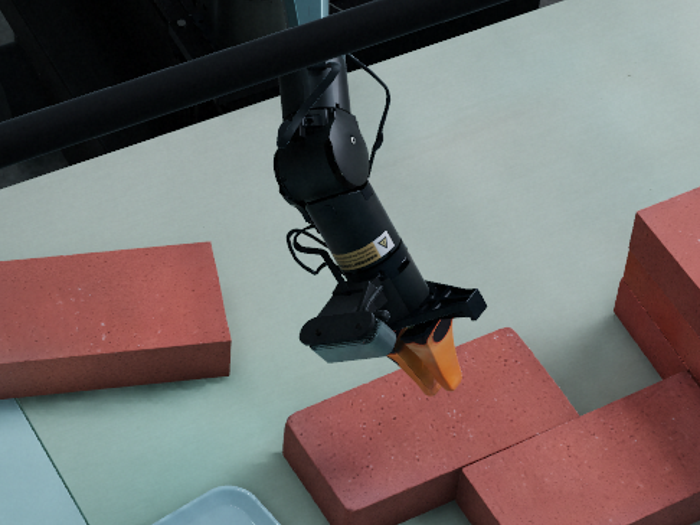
point (66, 511) camera depth ... 2.37 m
distance from camera to point (681, 212) ... 2.43 m
measured distance point (330, 277) to point (2, 162) ... 1.22 m
point (621, 159) range from camera ... 2.68 m
estimated 3D distance, point (681, 212) to point (66, 511) ... 0.61 m
depth to point (54, 440) ... 2.42 m
point (330, 277) distance from viewpoint ... 2.56 m
farther one between point (2, 162) and point (630, 126) ... Point (630, 126)
